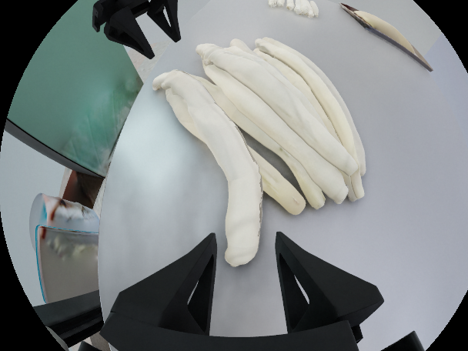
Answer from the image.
Query: State the lateral offset of the white dough rope @ [284, 108] with respect to the gripper tips. I need it in centimetres. No need to be exact. Use signs: + is right.
Result: +5
Query: Report fingertip-to-dough rope @ [249, 106] range. I need it in centimetres. No need to be exact.
Result: 16
Query: In this wrist-cam shot, is the point at [122, 39] on the left or the right side of the fingers?
Result: left
Query: Does the point at [119, 189] lie left or right of the jaws?
Result: left
Query: Looking down the gripper's axis, how far ahead of the tips is the white dough rope @ [284, 108] (centimetres)? No need to be exact.
Result: 11
Query: In the wrist camera image, what side-to-side and up-down translation aligns the tool tip with the point at [392, 105] (centimetres)? No need to be exact. Use signs: + is right and down.
Result: (+36, -14)
